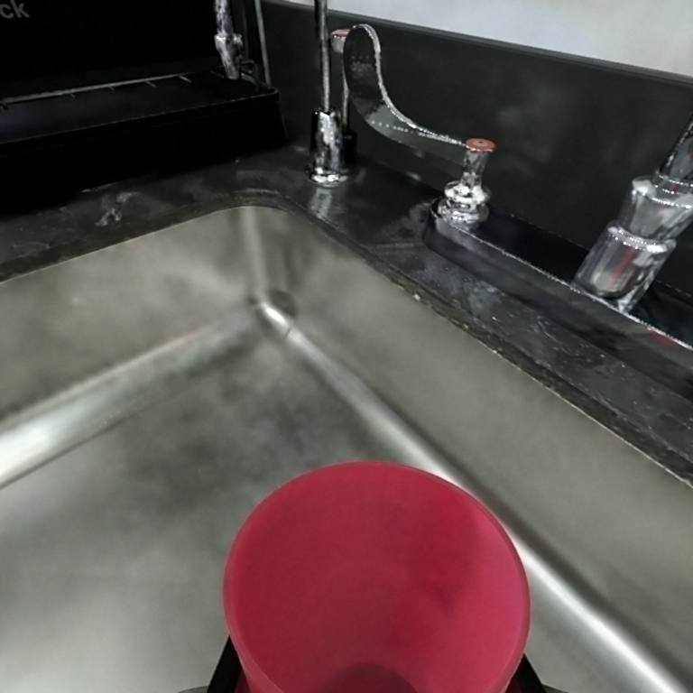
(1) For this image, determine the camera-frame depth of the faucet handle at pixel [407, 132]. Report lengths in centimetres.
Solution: 24.5
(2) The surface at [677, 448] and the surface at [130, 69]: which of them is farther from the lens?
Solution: surface at [130, 69]
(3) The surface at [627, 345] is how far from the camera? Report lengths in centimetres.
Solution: 19.4
